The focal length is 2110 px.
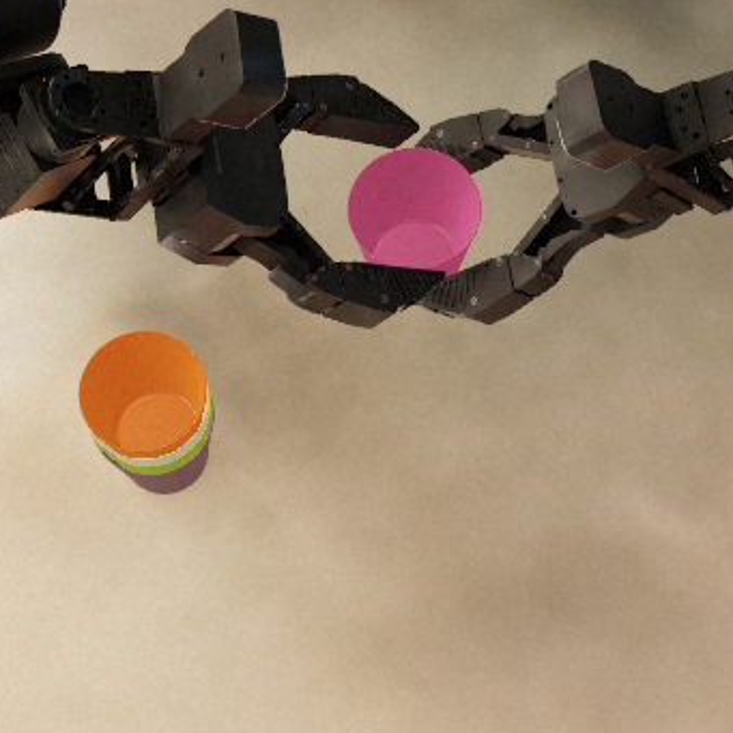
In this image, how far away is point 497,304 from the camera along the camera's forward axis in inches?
49.15

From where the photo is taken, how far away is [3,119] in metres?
1.097

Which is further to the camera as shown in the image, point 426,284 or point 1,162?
point 426,284

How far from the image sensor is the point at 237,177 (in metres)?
1.143

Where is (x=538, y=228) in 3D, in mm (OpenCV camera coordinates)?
(101, -81, 1237)

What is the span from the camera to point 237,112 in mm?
1068

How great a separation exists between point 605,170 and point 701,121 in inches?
2.38

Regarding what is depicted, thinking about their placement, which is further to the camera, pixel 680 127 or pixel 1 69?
pixel 680 127

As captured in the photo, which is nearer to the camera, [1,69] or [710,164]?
[1,69]

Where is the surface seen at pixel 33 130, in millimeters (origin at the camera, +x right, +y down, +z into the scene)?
(-172, -122, 1080)

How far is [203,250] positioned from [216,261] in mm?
15

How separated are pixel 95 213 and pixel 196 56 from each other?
13.5 centimetres

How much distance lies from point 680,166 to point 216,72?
307mm

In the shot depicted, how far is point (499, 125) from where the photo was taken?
49.88 inches

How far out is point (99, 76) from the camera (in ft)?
3.574

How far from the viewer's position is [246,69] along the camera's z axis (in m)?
1.046

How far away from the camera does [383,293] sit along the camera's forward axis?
1194mm
